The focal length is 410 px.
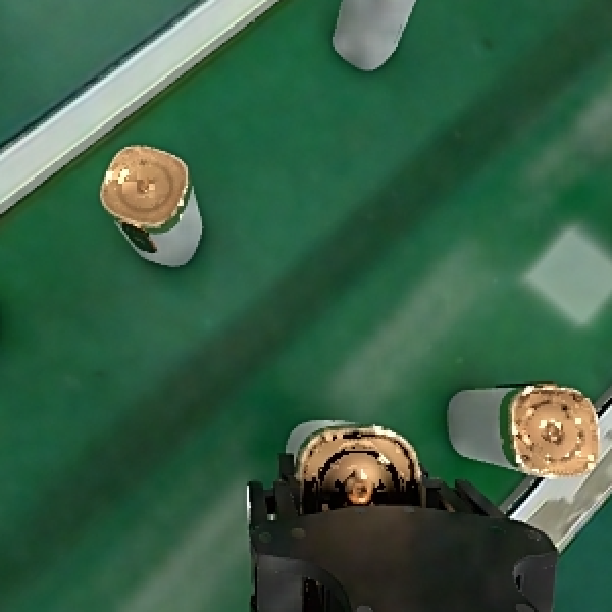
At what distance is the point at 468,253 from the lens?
34.2 cm

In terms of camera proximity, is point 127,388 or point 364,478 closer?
point 364,478

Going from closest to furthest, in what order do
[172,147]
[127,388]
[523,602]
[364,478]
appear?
1. [523,602]
2. [364,478]
3. [127,388]
4. [172,147]

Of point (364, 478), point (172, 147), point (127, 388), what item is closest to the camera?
point (364, 478)

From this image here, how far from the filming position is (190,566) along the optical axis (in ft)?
0.838

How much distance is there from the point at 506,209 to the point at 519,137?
65 millimetres

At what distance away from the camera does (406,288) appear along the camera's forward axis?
328mm

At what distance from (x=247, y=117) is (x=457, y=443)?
29.7 cm

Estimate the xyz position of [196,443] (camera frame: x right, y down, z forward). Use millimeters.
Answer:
(-83, 101, 275)

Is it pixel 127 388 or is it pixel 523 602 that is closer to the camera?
pixel 523 602

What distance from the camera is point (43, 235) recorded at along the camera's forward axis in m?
0.293

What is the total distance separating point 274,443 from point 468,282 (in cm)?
19.2

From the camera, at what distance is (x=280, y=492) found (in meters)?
0.150

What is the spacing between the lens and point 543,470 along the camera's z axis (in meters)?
0.234

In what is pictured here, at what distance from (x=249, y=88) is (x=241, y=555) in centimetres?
36.0

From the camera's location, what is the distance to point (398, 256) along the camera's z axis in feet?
1.093

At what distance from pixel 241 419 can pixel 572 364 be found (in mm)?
250

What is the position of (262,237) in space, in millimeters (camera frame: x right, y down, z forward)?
(-41, -49, 320)

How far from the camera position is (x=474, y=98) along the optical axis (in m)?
0.378

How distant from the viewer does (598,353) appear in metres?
0.339

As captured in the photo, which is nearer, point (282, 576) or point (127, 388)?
point (282, 576)

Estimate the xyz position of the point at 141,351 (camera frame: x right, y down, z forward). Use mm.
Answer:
(-126, 37, 284)

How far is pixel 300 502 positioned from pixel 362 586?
59 millimetres
